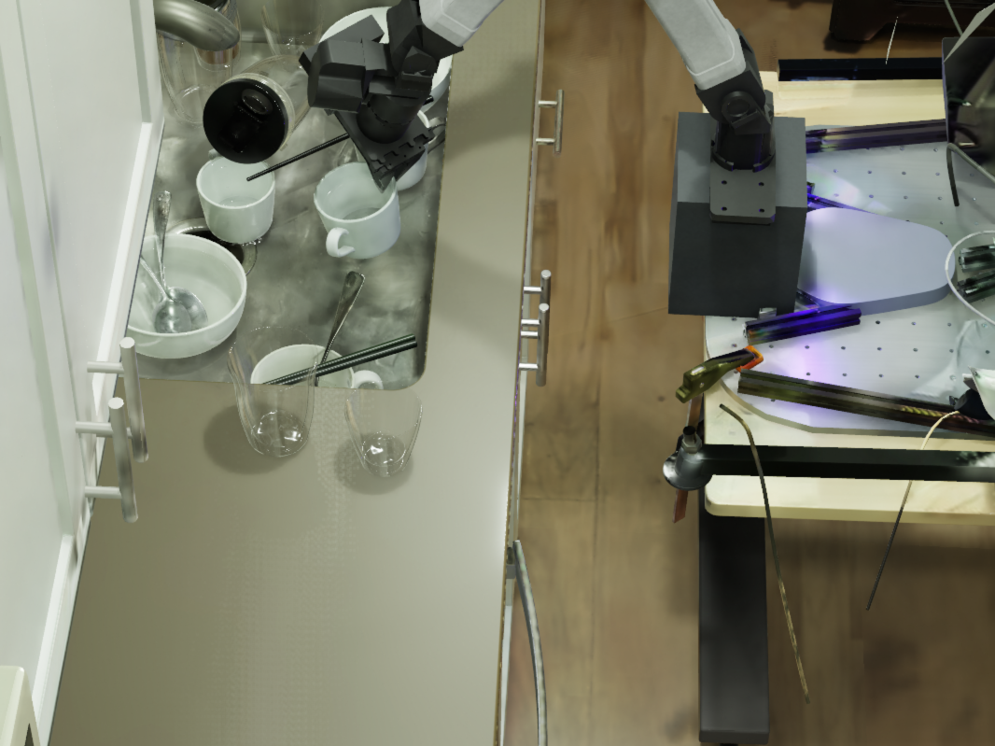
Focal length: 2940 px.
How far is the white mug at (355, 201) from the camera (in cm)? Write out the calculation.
Actual size ≈ 10.6 cm
Endpoints: (351, 162), (363, 258)
Size in pixels = √((363 - 351)² + (258 - 162)²) = 97 px
Distance from the camera = focal length · actual size / size in pixels = 2940 · 10.6 / 97 = 321.3 cm
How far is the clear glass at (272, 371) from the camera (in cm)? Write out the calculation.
Actual size ≈ 13.2 cm
Endpoints: (272, 324), (272, 456)
Size in pixels = 456 - 324 = 132 px
Distance from the camera = focal length · actual size / size in pixels = 2940 · 13.2 / 132 = 294.0 cm
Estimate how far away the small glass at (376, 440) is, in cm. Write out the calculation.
Actual size ≈ 9.2 cm
Endpoints: (370, 473), (389, 381)
Size in pixels = √((389 - 370)² + (473 - 381)²) = 94 px
Distance from the camera = focal length · actual size / size in pixels = 2940 · 9.2 / 94 = 287.7 cm
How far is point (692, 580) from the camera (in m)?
3.968
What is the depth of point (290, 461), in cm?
289.3
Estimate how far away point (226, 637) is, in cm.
275.0
